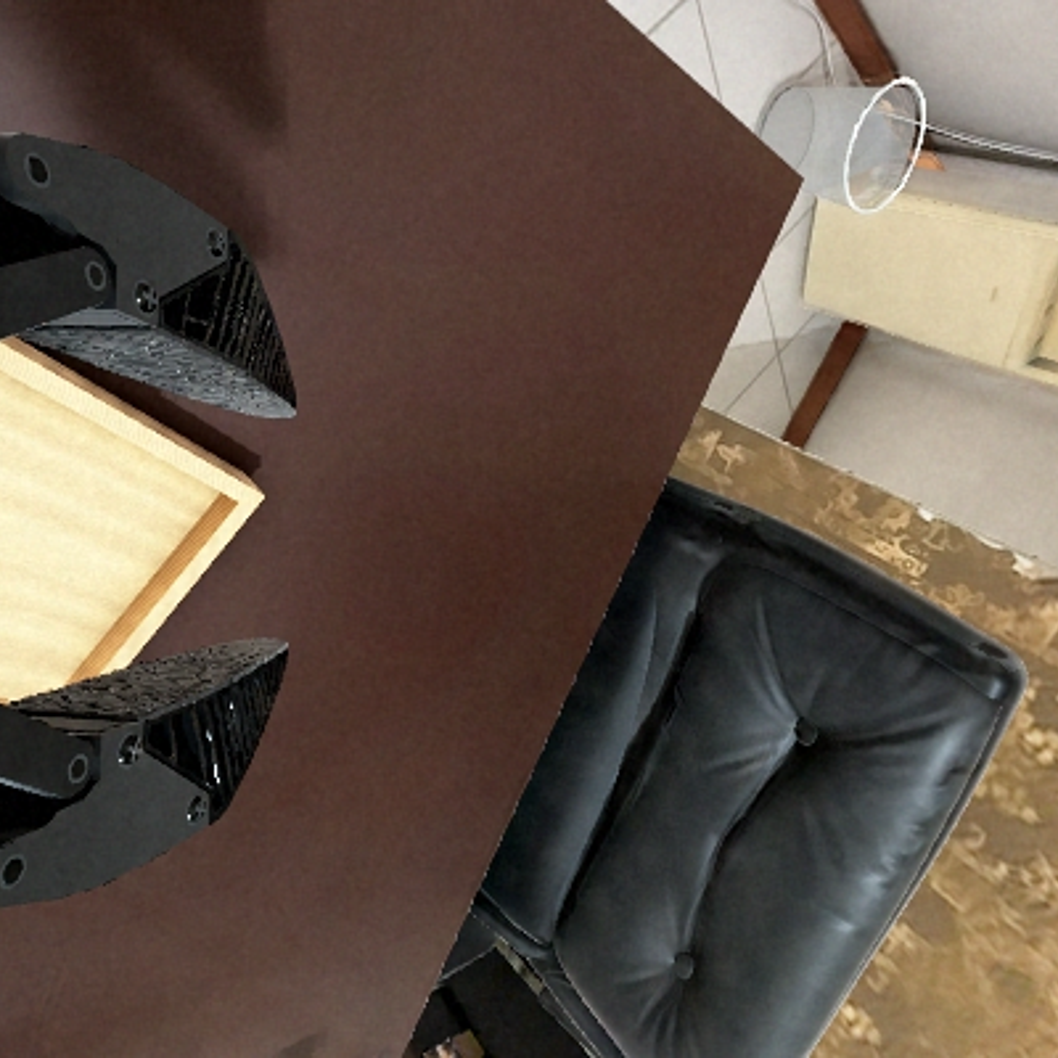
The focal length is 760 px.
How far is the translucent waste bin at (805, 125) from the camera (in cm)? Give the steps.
True size ≈ 22.3 cm
Edges: (840, 87), (848, 206)
Size in pixels = √((848 − 840)² + (206 − 87)²) = 119 px
Depth = focal length × true size / size in pixels = 760 × 22.3 / 119 = 142.4 cm
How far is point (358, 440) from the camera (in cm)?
39.2
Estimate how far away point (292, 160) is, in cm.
30.9
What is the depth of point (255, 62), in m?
0.28
